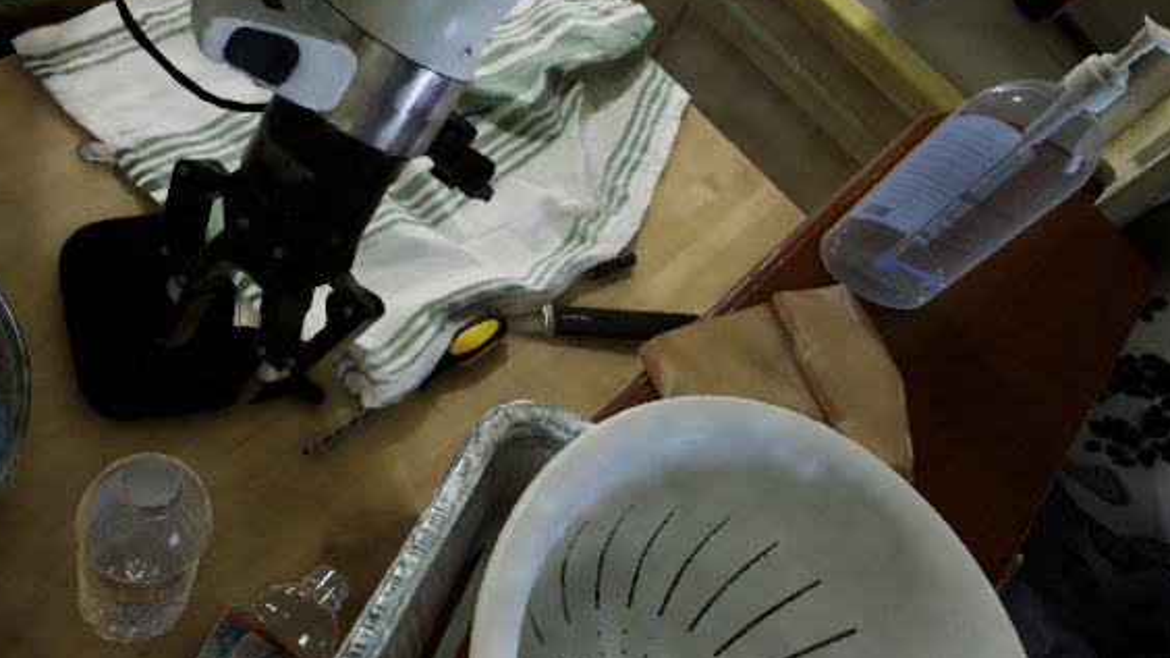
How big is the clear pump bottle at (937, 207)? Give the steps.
True size ~ 20.3 cm
Opposite edges: (839, 282), (1076, 103)
Apparent size = sqrt((1076 - 839)**2 + (282 - 103)**2) = 297 px
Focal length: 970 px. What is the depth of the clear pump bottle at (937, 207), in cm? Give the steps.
Distance = focal length * true size / apparent size = 970 * 20.3 / 297 = 66.3 cm
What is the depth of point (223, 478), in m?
0.665
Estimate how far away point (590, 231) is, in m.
0.884
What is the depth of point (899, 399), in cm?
70.8
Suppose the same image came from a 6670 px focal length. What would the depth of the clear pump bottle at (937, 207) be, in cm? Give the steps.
Distance = focal length * true size / apparent size = 6670 * 20.3 / 297 = 455.9 cm
